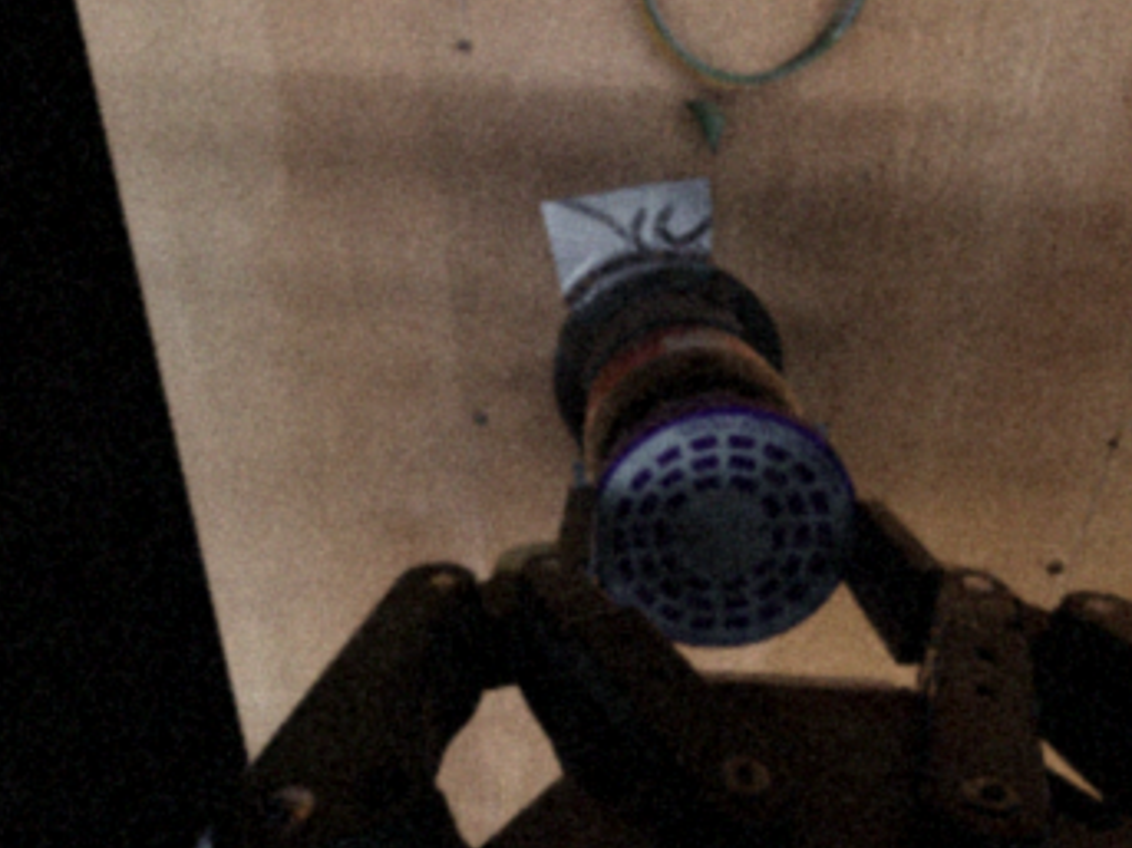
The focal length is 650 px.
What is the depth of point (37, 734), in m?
0.56
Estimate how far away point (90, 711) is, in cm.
62.3
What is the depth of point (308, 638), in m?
0.36
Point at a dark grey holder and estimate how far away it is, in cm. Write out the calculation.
Pixel: (605, 282)
Edges: (558, 347), (759, 298)
Apparent size = √((759 − 558)² + (347 − 298)²) = 207 px
Actual size ≈ 9.1 cm
Distance = focal length × actual size ÷ apparent size = 650 × 9.1 ÷ 207 = 28.6 cm
